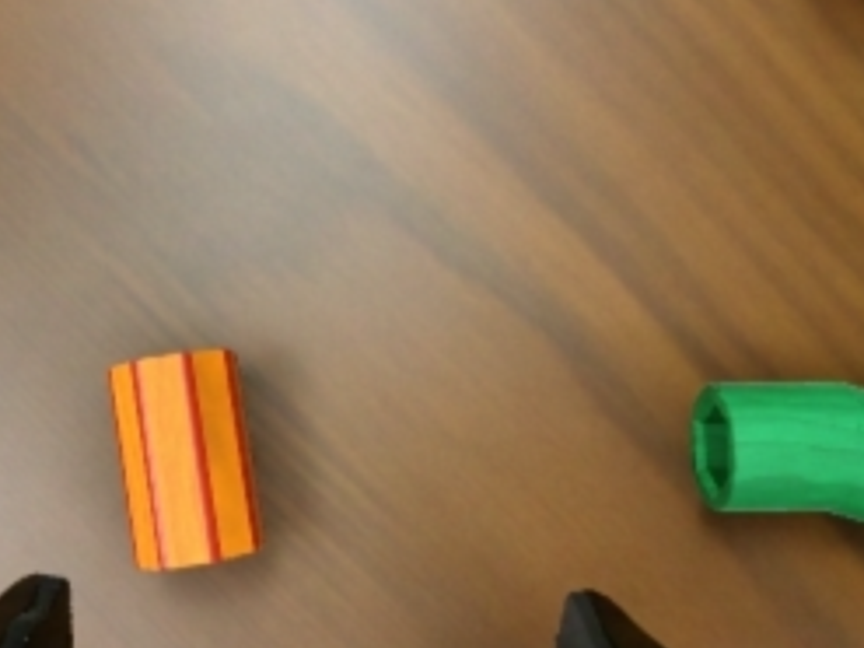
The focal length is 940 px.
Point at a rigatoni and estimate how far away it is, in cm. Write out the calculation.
Position in the image: (176, 425)
Endpoints: (171, 353), (201, 563)
Apparent size = √((201 − 171)² + (563 − 353)²) = 212 px
Physical size ≈ 3.4 cm
Distance from the camera = focal length × physical size ÷ apparent size = 940 × 3.4 ÷ 212 = 15.1 cm
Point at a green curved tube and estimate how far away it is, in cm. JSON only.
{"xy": [841, 464], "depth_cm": 14.4}
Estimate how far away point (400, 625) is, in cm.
16.7
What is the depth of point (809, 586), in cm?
16.3
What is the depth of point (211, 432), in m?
0.153
